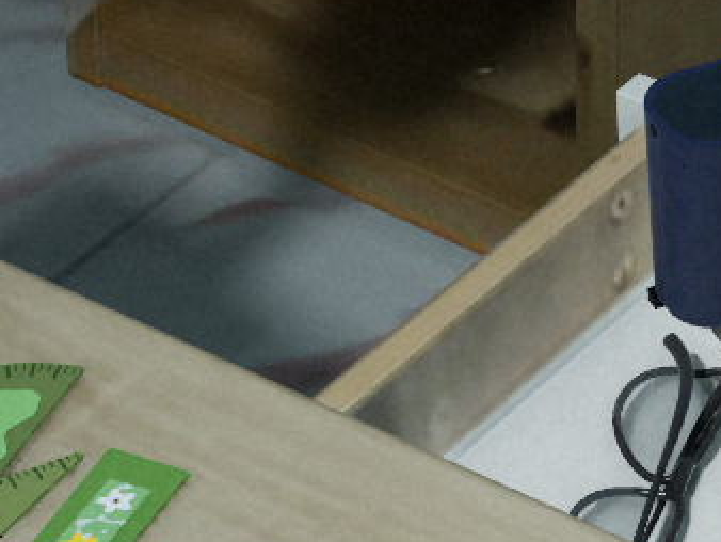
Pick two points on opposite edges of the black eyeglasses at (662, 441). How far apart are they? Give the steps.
Physical size ≈ 3.8 cm
Endpoints: (612, 420), (701, 458)
Size in pixels = sqrt((701 - 612)^2 + (458 - 420)^2) = 97 px
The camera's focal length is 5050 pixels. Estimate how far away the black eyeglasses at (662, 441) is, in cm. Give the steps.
Depth = focal length * physical size / size in pixels = 5050 * 3.8 / 97 = 197.8 cm
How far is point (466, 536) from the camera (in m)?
1.771
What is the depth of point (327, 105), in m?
3.178
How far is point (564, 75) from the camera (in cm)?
321.3
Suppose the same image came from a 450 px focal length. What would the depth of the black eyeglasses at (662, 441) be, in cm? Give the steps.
Depth = focal length * physical size / size in pixels = 450 * 3.8 / 97 = 17.6 cm
